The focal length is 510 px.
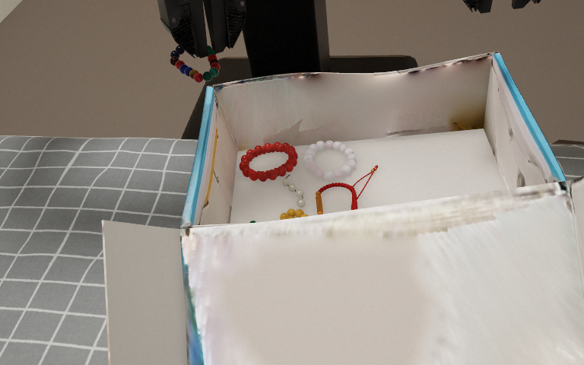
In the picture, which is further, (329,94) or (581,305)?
(329,94)

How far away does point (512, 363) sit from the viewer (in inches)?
16.48

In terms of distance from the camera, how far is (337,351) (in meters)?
0.449

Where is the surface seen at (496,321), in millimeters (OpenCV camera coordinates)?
(171, 116, 427)

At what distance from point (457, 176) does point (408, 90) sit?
0.124 m

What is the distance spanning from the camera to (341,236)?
18.24 inches

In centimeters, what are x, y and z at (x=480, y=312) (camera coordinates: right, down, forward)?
(15.9, 10.9, 43.2)

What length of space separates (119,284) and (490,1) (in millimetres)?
430

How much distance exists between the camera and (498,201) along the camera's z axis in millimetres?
450

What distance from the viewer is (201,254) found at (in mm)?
481

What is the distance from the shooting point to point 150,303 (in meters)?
0.414

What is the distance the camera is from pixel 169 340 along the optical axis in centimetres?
43.5

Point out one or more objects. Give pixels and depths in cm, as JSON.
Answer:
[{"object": "white bead jewellery", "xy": [302, 201], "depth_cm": 63.1}, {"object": "multicolour bead bracelet", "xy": [206, 76], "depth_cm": 52.6}, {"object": "red bead bracelet", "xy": [257, 150], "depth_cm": 71.4}, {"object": "red cord bracelet", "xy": [318, 211], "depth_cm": 62.1}, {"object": "pale bead bracelet", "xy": [350, 154], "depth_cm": 67.8}]

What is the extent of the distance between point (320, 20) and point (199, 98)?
1.464ft

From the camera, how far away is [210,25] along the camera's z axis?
0.541 meters

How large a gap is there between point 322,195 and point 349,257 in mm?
193

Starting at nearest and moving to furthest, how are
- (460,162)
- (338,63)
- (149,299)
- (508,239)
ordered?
(149,299)
(508,239)
(460,162)
(338,63)

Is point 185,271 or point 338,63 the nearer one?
point 185,271
